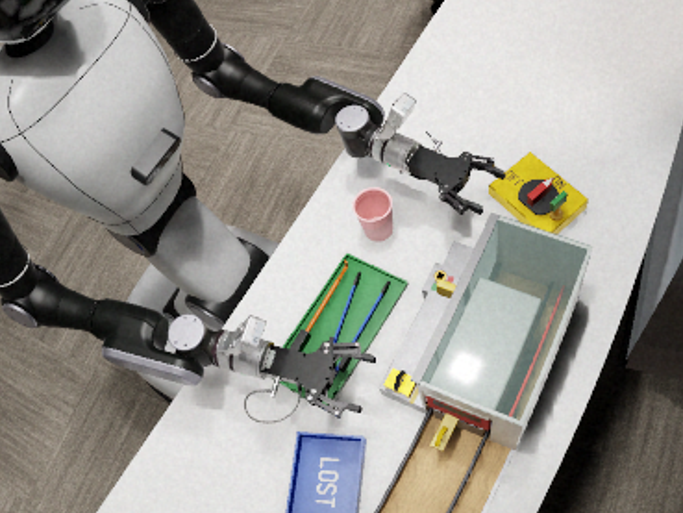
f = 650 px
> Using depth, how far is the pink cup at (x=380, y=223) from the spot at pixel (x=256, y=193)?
1182 mm
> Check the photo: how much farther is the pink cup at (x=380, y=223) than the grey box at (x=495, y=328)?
228 mm
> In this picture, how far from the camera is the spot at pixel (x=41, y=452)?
1864 mm
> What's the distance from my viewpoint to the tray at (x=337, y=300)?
1101 mm
